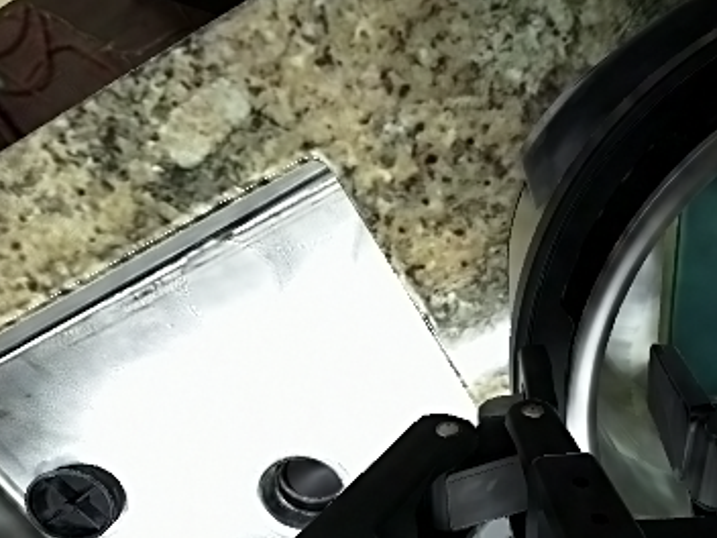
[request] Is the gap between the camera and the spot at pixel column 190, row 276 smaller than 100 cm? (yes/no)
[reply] yes
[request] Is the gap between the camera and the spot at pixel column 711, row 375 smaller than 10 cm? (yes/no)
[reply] no
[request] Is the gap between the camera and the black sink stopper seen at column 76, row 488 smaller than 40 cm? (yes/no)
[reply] no
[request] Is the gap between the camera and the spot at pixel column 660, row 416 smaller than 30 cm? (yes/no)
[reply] yes
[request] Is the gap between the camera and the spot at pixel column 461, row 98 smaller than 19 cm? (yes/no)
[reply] no
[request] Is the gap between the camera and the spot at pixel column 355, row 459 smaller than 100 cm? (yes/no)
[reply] yes
